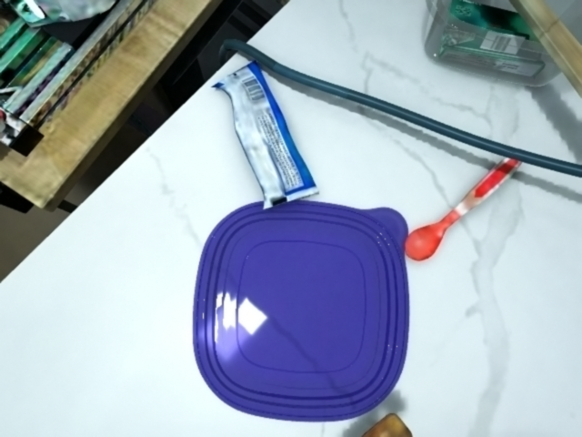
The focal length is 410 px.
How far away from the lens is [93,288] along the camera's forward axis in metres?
0.335

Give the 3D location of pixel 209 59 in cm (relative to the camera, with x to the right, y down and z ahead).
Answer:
(-28.1, -54.7, 140.7)

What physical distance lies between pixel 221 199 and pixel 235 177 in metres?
0.023

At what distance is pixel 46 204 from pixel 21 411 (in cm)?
31.4

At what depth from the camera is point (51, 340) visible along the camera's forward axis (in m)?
0.326

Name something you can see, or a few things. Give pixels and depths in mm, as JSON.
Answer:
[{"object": "red spoon", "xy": [420, 248], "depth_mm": 343}, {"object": "purple lid", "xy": [330, 342], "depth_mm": 324}, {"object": "dark teal power cable", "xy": [425, 122], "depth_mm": 323}, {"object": "clear plastic container", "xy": [484, 55], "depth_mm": 348}, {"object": "blue white packet", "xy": [293, 181], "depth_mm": 348}]

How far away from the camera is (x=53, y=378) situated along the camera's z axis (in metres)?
0.319

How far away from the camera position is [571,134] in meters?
0.371

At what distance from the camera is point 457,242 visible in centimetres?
34.7

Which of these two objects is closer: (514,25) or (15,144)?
(514,25)

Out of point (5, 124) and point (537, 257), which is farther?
point (5, 124)

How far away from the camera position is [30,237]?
126.6cm

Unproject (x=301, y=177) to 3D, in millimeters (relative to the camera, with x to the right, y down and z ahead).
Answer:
(9, -35, 353)

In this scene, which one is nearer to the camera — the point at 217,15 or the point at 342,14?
the point at 342,14

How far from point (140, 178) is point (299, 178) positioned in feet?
0.457

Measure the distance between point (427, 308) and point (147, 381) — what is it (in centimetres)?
23.1

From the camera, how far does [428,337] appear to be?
12.97 inches

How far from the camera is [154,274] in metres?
0.338
